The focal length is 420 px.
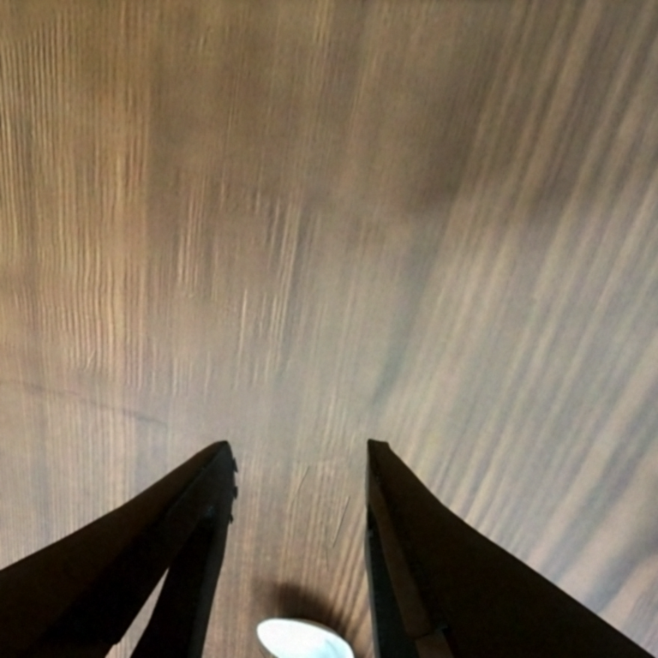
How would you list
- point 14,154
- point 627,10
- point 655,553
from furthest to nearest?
point 655,553
point 14,154
point 627,10

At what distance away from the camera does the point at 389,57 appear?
150 millimetres

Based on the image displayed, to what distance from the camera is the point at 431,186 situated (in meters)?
0.162

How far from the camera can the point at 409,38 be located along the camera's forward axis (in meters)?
0.148

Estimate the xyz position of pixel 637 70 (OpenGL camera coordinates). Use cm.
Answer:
(10.6, 8.9, -14.3)

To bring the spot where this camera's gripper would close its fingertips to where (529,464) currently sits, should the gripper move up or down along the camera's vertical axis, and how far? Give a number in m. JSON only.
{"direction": "down", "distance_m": 0.031}

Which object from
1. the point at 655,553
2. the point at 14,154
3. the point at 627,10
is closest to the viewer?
the point at 627,10

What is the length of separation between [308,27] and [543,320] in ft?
0.473

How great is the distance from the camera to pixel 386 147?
0.159 metres

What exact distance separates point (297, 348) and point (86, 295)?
0.102m

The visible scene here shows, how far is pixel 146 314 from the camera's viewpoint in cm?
19.3

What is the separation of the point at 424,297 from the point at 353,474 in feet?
0.313

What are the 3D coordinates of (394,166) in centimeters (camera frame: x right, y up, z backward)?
(2.5, 6.3, -16.1)

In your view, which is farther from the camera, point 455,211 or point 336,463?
point 336,463

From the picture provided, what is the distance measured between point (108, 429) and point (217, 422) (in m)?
0.060

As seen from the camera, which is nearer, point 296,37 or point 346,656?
point 296,37

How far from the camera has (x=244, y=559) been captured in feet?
0.767

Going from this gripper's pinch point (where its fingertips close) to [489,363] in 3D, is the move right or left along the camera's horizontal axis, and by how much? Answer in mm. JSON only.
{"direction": "right", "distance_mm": 77}

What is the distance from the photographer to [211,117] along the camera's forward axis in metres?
0.163

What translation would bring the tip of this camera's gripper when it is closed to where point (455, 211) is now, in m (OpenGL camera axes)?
(0.057, 0.078, -0.064)

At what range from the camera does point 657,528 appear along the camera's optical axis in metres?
0.198

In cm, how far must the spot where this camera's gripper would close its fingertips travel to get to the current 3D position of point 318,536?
14.6

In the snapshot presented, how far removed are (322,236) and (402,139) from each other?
0.157 ft

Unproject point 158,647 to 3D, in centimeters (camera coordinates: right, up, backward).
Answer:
(-3.0, -5.5, -7.3)

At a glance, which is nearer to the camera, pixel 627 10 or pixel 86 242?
pixel 627 10

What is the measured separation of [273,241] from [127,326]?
8.3 centimetres

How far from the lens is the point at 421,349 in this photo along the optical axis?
18.3 centimetres
